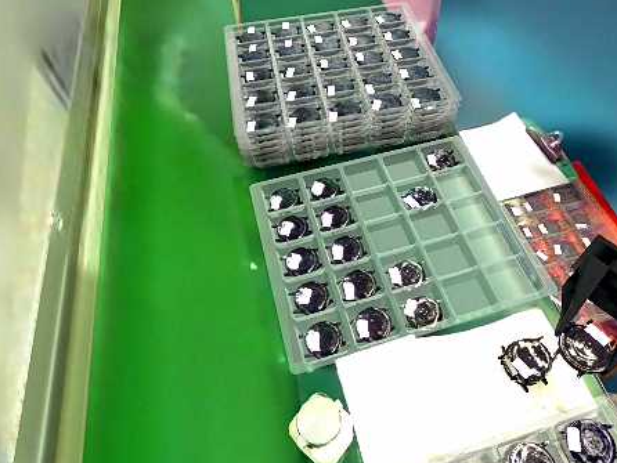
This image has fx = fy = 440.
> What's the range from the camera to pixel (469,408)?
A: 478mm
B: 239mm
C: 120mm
A: 478mm
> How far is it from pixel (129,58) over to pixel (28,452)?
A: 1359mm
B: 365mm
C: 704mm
C: 704mm
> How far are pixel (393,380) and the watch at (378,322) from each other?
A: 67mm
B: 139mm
A: 67mm
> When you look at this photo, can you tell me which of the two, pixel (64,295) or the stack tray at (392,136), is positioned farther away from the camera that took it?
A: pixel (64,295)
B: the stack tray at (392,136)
B: the stack tray at (392,136)
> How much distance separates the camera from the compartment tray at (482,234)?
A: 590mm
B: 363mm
A: 590mm
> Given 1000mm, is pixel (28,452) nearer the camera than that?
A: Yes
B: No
A: Yes
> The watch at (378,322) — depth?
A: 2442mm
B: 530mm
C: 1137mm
B: 530mm
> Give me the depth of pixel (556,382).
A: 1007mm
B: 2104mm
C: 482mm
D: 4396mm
C: 482mm
